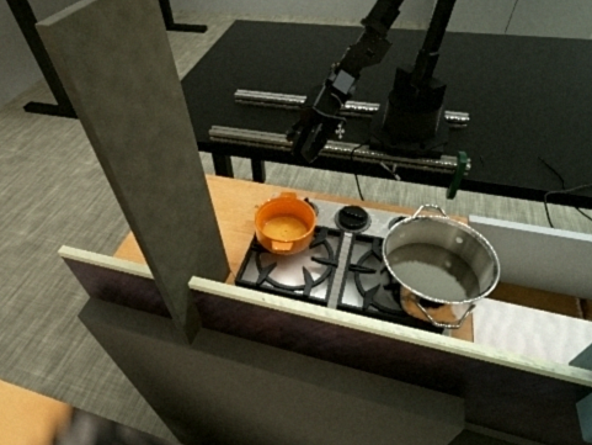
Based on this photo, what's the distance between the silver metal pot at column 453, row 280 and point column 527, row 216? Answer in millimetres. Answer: 1351
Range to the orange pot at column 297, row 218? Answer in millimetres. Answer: 637
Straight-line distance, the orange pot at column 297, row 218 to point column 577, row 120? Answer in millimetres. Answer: 709
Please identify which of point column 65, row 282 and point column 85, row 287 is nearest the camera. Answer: point column 85, row 287
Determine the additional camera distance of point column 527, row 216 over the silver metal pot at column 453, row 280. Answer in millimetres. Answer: 1134
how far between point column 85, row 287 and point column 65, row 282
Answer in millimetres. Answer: 1065
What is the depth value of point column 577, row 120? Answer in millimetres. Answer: 916
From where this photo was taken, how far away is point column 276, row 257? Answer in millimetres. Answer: 614
